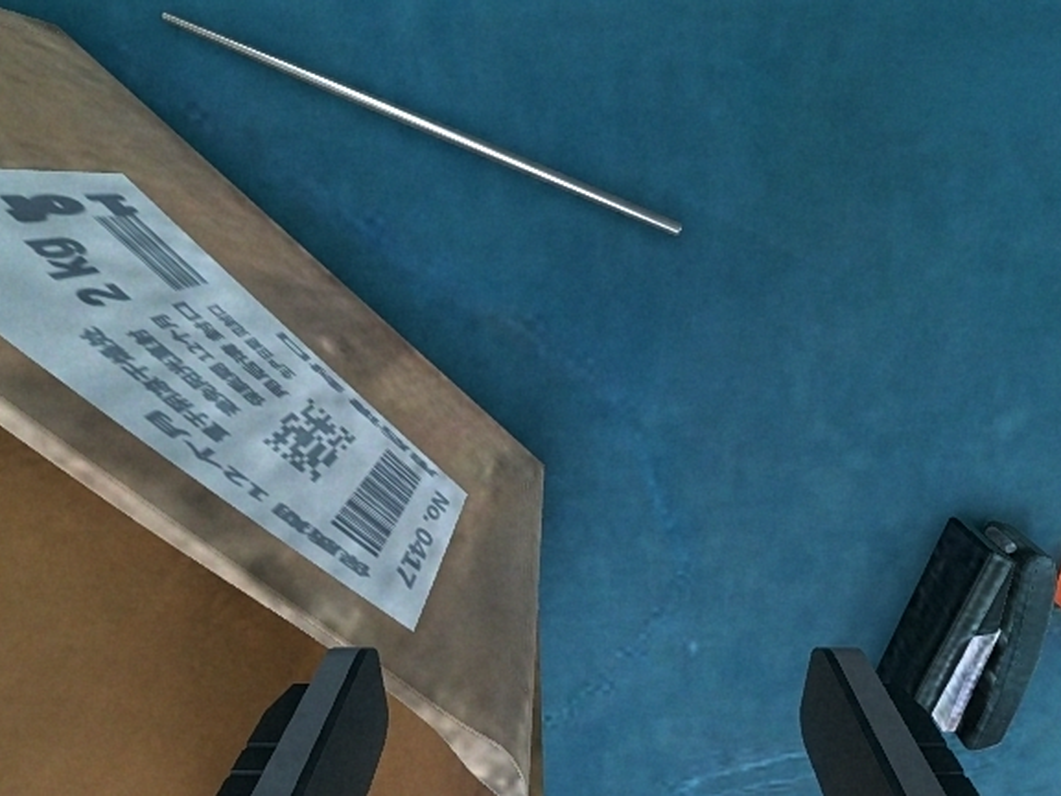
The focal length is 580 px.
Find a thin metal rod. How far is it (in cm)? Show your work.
Pixel: (336, 85)
Edge pixels: (162, 14), (679, 230)
Apparent span = √((679 − 162)² + (230 − 14)²) = 560 px
Physical span ≈ 17.9 cm
Depth = focal length × physical span ÷ apparent span = 580 × 17.9 ÷ 560 = 18.5 cm
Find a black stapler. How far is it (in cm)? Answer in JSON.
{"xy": [995, 627], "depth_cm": 25.5}
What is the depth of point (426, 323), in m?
0.223
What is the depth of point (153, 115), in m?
0.193
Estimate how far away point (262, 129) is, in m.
0.197
